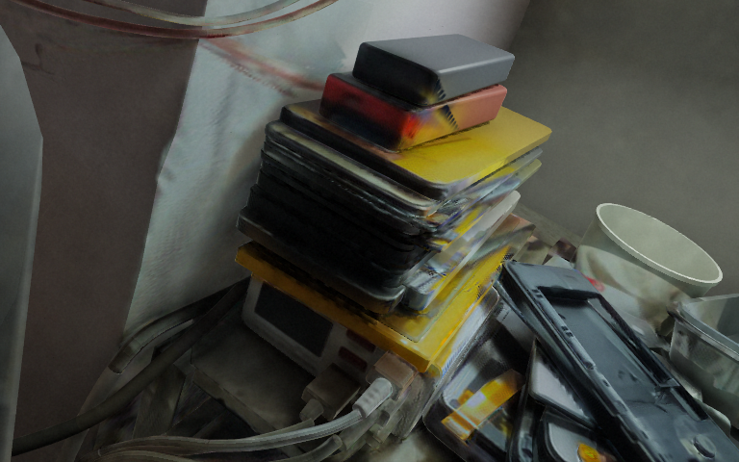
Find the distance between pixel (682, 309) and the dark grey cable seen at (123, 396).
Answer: Roughly 27.4 cm.
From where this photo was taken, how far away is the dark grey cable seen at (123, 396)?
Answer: It's about 22.5 cm away.
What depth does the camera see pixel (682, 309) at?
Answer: Approximately 31.7 cm.
